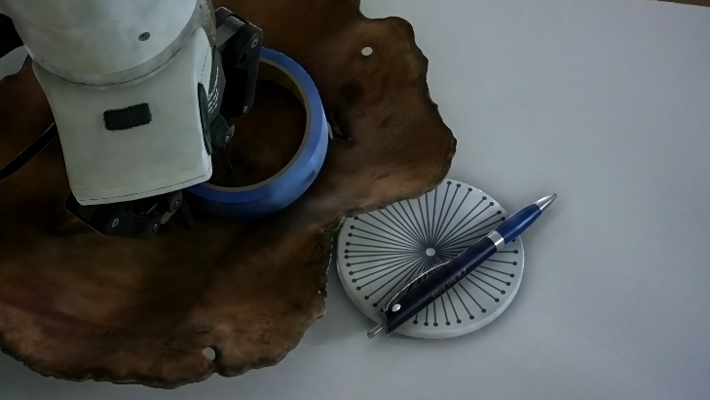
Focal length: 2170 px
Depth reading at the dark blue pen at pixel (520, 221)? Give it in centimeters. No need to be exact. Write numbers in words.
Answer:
One hundred eighteen centimetres.
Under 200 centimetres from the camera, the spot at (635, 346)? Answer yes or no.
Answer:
Yes.
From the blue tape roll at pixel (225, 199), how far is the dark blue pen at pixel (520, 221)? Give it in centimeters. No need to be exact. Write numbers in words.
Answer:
Sixteen centimetres.
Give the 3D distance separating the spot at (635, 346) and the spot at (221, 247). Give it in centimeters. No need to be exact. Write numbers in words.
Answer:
Twenty-three centimetres.
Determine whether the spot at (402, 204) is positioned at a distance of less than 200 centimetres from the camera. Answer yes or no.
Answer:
Yes.
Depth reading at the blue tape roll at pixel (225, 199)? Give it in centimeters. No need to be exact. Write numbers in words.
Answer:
One hundred seventeen centimetres.
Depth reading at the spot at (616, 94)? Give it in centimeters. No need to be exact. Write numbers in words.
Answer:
One hundred twenty-six centimetres.
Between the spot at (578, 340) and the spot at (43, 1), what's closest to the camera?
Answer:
The spot at (43, 1).
